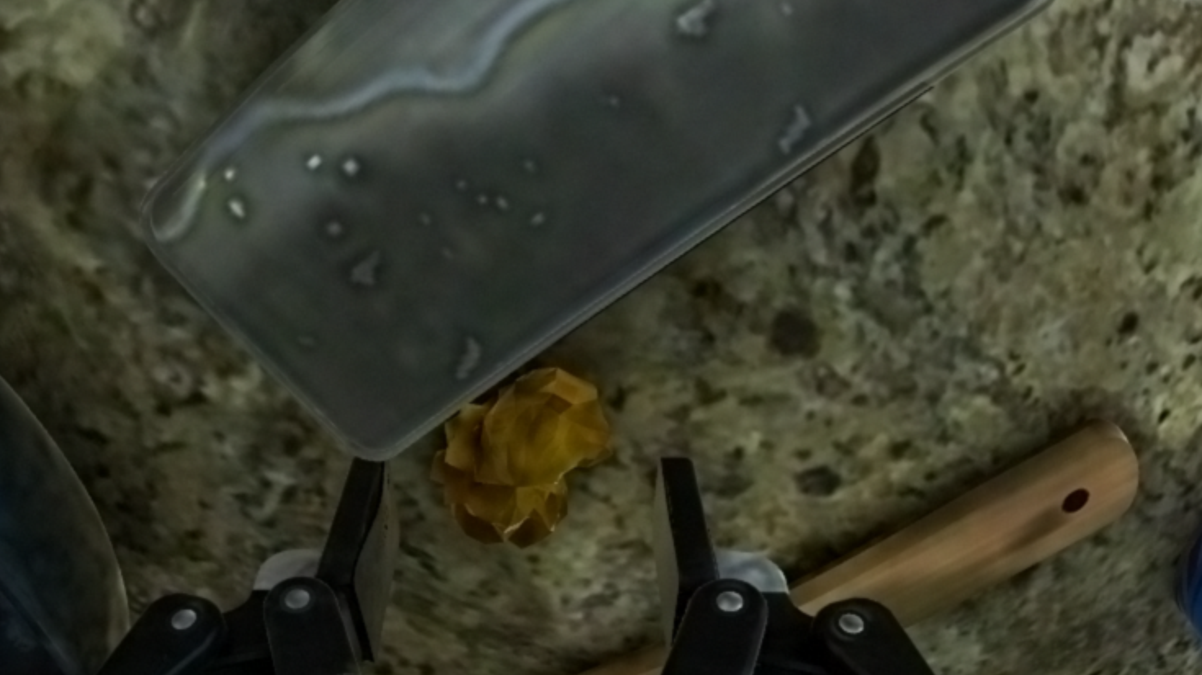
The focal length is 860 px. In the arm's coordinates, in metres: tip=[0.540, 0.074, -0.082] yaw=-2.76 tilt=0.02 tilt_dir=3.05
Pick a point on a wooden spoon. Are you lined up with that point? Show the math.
Wooden spoon: pixel (1073, 499)
Where the gripper would land: (524, 441)
Error right in the picture: about 0.139 m
Error up in the picture: about -0.016 m
Picture right, in the arm's axes = (cos(yaw), sin(yaw)) = (cos(-2.76), sin(-2.76)) = (-0.928, -0.372)
Picture up, in the arm's axes = (-sin(yaw), cos(yaw)) = (0.372, -0.928)
Move = error right * picture right + error up * picture up = 0.139 * (-0.928, -0.372) + (-0.016) * (0.372, -0.928) = (-0.135, -0.037) m
Target = tip + move = (0.540, 0.074) + (-0.135, -0.037) = (0.405, 0.037) m
Distance to move = sqrt((-0.135)^2 + (-0.037)^2) = 0.140 m
Lined up (within 0.02 m)? 0.140 >= 0.02, so no
